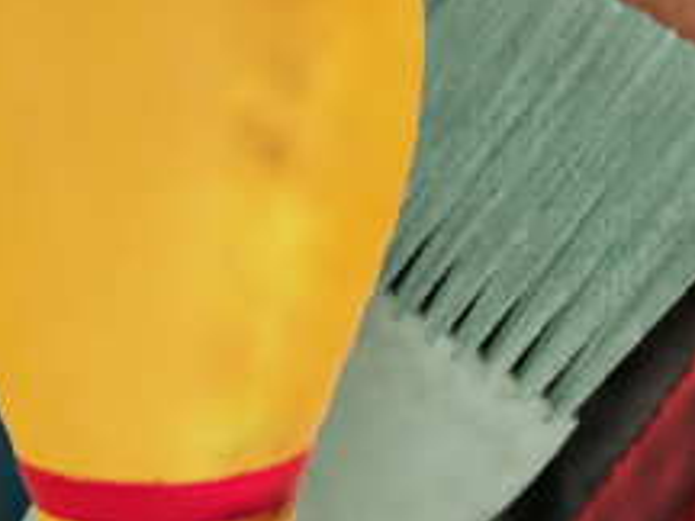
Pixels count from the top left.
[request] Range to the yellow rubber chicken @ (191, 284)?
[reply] 14.7 centimeters
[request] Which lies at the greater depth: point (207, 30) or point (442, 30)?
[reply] point (442, 30)
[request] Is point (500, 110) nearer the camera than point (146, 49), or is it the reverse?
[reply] point (146, 49)
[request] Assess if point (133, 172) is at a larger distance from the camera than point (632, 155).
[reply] no
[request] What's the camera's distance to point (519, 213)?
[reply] 20.6 centimeters
